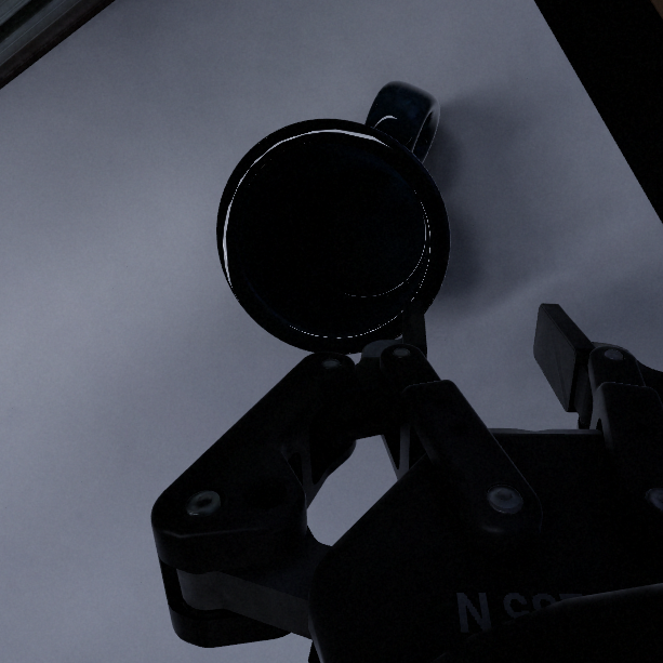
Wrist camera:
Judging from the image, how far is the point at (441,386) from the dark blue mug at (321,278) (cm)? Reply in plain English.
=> 19.5 cm
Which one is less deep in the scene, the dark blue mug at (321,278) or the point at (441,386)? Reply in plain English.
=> The point at (441,386) sits closer.
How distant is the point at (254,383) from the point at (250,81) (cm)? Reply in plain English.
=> Somewhere around 19.4 cm.
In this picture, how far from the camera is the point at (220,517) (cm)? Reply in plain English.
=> Roughly 8.0 cm from the viewpoint.
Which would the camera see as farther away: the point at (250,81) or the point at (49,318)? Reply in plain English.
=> The point at (49,318).
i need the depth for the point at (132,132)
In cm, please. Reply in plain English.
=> About 31.2 cm from the camera.
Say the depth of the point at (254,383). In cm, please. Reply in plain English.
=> Estimated at 33.0 cm.
